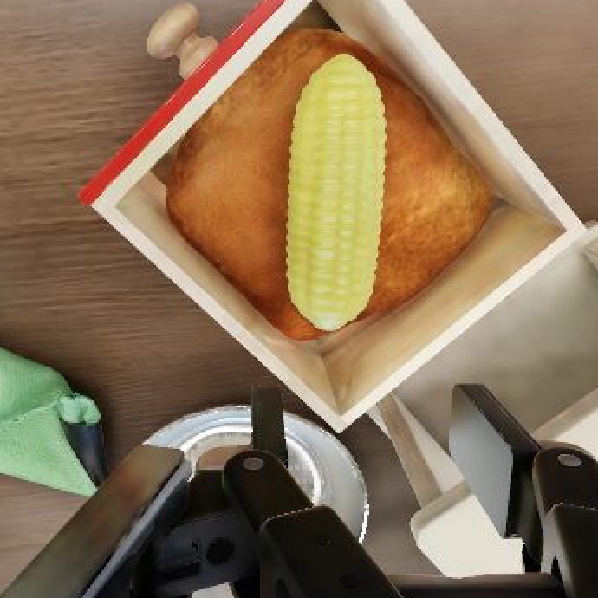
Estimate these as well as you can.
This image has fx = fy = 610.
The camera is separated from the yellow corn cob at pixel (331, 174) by 0.196 meters.
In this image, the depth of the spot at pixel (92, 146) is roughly 0.272 meters.
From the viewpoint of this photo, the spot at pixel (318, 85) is 0.193 meters away.
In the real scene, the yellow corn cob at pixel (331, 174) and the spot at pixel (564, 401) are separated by 0.212 meters, point to point.
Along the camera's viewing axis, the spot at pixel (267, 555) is 0.095 meters out.
